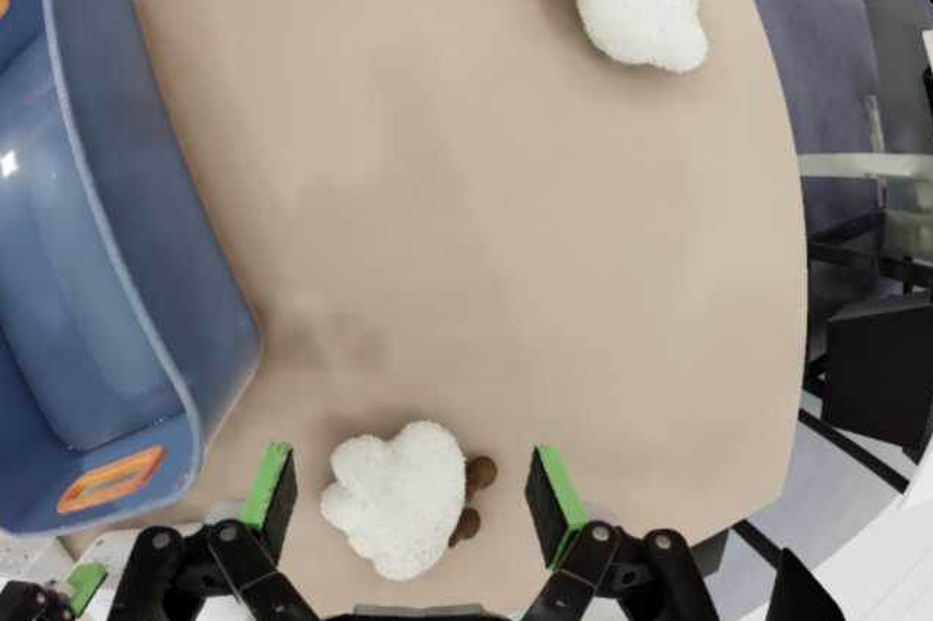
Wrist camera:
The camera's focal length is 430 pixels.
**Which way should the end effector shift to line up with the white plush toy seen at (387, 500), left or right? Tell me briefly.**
Pretty sure it's left.

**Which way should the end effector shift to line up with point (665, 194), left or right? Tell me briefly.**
Pretty sure it's right.

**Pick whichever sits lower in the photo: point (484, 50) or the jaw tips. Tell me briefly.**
In the photo, the jaw tips appear lower than point (484, 50).

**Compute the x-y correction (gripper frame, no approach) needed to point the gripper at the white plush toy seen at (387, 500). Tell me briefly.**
It's 1.1 cm left and 5.1 cm down.

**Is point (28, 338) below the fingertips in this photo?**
No.

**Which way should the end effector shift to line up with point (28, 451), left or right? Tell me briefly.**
Pretty sure it's left.

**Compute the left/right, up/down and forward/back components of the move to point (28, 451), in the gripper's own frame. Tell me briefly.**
You'd move 24.7 cm left, 4.3 cm down and 2.4 cm forward.

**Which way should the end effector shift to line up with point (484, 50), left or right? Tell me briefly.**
Pretty sure it's right.

